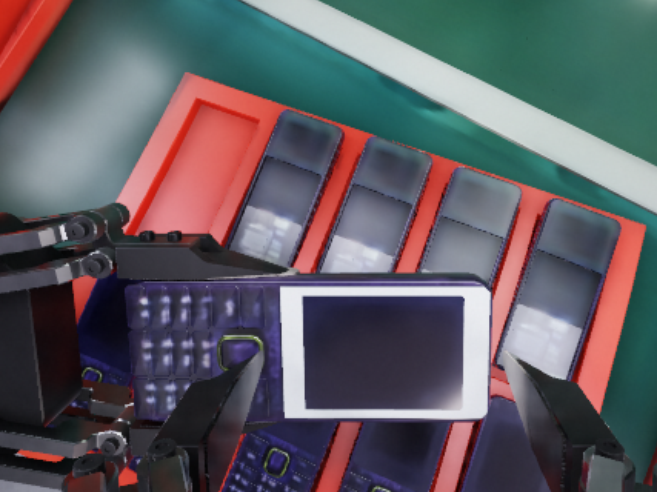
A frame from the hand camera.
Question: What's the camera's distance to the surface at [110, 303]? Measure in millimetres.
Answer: 397 mm

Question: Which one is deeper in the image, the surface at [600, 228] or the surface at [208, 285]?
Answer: the surface at [600, 228]

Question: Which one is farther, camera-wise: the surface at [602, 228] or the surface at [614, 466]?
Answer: the surface at [602, 228]

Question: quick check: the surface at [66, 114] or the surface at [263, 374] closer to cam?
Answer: the surface at [263, 374]

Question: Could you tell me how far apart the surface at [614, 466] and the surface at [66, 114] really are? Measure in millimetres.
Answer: 491 mm

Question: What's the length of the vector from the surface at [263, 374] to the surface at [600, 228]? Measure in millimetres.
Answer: 269 mm

